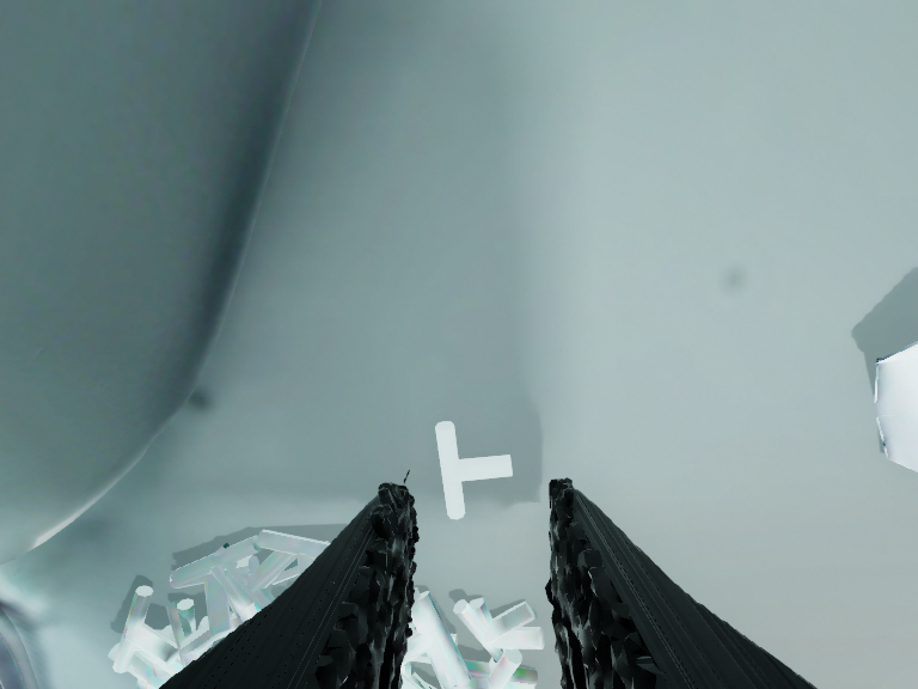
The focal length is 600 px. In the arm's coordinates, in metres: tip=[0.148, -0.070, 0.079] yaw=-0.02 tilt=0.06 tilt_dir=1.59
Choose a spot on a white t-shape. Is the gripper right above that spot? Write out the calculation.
White t-shape: at (453, 481)
Where the gripper would land: (479, 480)
Error right in the picture ≈ -0.004 m
Error up in the picture ≈ 0.002 m
Picture right, in the arm's axes = (cos(yaw), sin(yaw)) = (cos(-0.02), sin(-0.02)) = (1.000, -0.020)
Picture up, in the arm's axes = (-sin(yaw), cos(yaw)) = (0.020, 1.000)
Move = error right × picture right + error up × picture up = -0.004 × (1.000, -0.020) + 0.002 × (0.020, 1.000) = (-0.004, 0.002) m
Target = tip + move = (0.148, -0.070) + (-0.004, 0.002) = (0.144, -0.068) m
Length of the move = √((-0.004)² + 0.002²) = 0.004 m
Lined up (within 0.02 m)? 0.004 < 0.02, so yes
